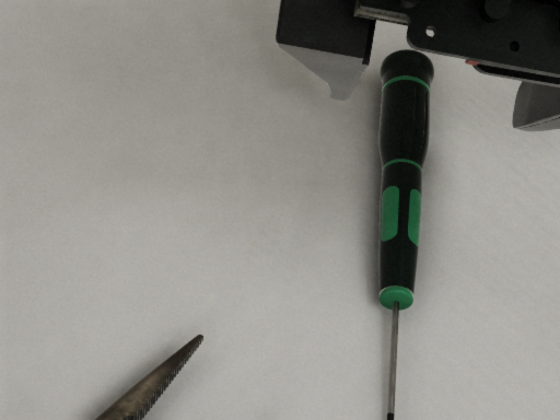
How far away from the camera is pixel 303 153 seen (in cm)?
40.4

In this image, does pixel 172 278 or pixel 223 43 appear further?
pixel 223 43

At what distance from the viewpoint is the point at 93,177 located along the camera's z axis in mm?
384

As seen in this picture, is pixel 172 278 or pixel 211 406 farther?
pixel 172 278

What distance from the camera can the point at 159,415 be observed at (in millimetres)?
332

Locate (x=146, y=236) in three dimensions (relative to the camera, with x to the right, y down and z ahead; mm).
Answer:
(-40, 8, 372)

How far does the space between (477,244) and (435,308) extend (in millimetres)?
31

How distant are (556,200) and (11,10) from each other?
197 millimetres

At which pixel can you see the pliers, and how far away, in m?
(156,383), 0.322 m

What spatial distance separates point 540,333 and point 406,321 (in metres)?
0.041

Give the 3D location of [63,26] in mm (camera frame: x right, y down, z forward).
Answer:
(-75, -63, 426)

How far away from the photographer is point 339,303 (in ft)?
1.200

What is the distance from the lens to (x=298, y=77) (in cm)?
42.7

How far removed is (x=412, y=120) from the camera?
1.305ft

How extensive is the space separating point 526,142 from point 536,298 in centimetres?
6.7

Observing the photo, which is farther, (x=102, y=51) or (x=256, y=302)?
(x=102, y=51)

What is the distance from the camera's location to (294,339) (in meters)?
0.355

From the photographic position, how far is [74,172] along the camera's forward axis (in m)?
0.384
